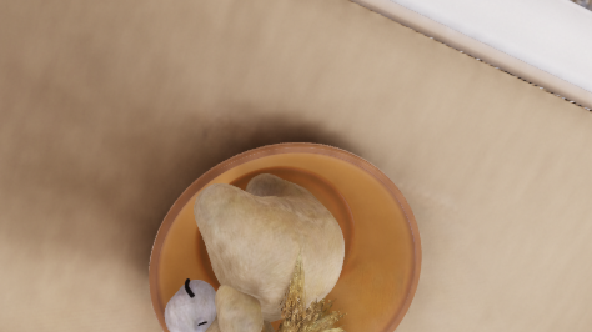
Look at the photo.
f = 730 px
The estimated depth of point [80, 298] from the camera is 23.0 centimetres.
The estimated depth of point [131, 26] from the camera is 20.7 centimetres.
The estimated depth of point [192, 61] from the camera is 21.3 centimetres.
